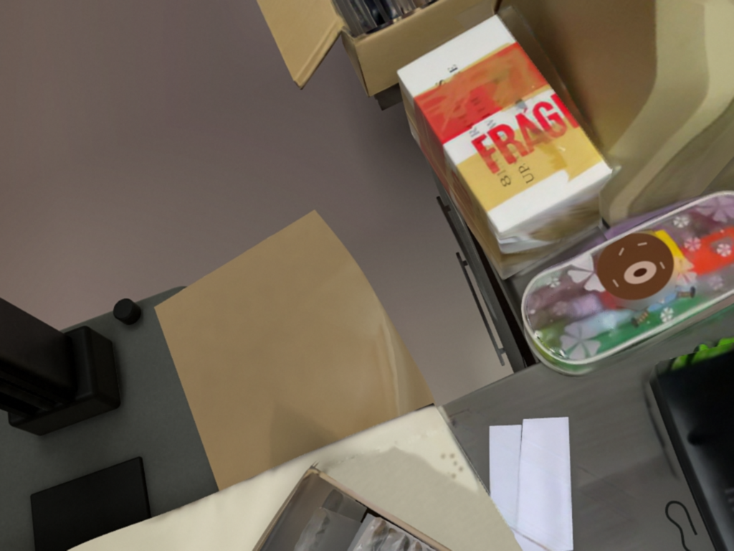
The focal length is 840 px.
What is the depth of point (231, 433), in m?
1.059
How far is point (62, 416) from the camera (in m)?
1.355
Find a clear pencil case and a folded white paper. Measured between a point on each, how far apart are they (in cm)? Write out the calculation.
Clear pencil case: at (659, 273), depth ≈ 65.5 cm
Folded white paper: at (517, 494), depth ≈ 66.1 cm
Difference in the image plane ≈ 20.5 cm
Depth difference = 66.1 − 65.5 = 0.6 cm
Total distance = √(difference in the image plane² + depth difference²) = √(20.5² + 0.6²) = 20.5 cm
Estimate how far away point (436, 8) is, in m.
0.736
